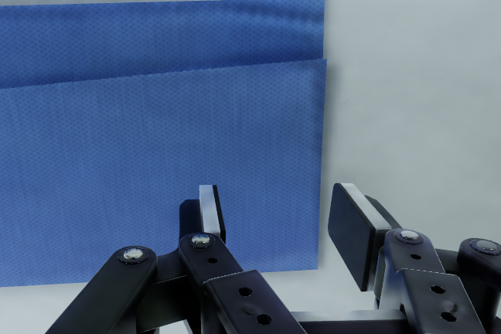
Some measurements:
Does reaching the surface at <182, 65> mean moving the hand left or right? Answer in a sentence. Aligning the TCP with the surface at <182, 65> requires a shift to the left.
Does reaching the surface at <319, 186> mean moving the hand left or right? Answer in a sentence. Aligning the TCP with the surface at <319, 186> requires a shift to the right.
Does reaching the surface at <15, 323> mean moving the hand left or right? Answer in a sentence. Aligning the TCP with the surface at <15, 323> requires a shift to the left.
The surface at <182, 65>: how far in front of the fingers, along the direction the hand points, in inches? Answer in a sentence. To be level with the surface at <182, 65>, the gripper must still advance 2.0 inches.
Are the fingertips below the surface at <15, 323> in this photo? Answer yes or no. No.
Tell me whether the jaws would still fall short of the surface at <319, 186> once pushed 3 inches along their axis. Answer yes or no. No.
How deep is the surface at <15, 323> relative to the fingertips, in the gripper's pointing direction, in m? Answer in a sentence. Only counting the approach direction, the surface at <15, 323> is forward of the fingertip plane by 0.052 meters.
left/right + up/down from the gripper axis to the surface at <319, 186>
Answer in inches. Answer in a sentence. Move the gripper 1.3 inches to the right and 0.5 inches down.
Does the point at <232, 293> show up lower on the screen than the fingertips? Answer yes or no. Yes.
